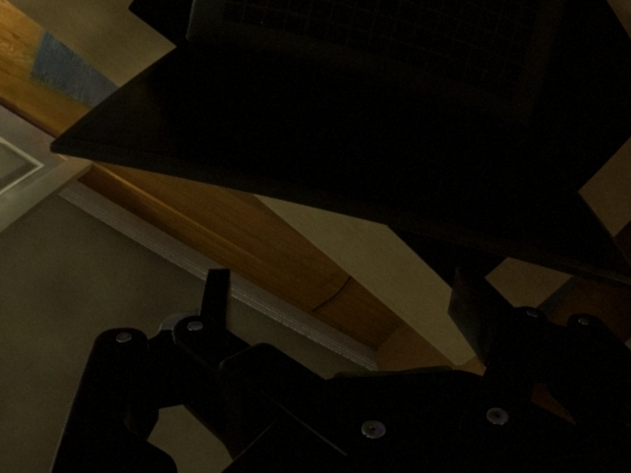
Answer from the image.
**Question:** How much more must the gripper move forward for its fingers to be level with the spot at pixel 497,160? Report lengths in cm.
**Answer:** 12.5 cm

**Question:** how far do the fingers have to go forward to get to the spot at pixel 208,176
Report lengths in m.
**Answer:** 0.029 m

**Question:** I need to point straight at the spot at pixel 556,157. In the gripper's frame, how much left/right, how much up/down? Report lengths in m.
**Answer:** 0.286 m right, then 0.019 m up

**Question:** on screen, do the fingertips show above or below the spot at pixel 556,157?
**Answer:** below

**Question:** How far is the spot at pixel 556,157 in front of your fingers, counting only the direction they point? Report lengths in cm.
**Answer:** 23.9 cm

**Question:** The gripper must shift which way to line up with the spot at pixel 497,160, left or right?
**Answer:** right

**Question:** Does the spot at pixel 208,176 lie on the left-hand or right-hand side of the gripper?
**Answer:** left

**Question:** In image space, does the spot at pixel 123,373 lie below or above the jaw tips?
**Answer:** below

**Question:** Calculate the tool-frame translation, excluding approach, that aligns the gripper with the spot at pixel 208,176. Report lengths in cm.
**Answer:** 5.3 cm left, then 3.4 cm up

